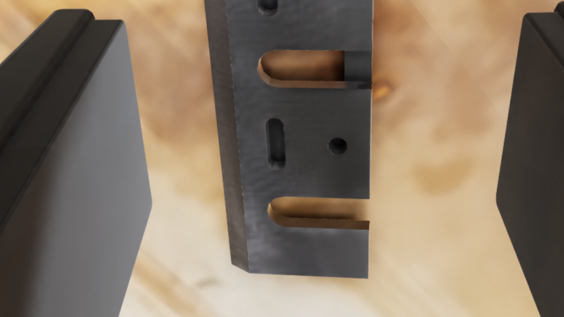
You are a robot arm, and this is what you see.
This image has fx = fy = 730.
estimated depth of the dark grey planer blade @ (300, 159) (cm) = 12.4
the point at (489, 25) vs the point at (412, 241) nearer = point at (489, 25)
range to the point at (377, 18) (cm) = 11.7
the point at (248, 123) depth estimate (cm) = 12.2
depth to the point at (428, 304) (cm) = 14.8
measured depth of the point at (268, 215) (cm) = 13.1
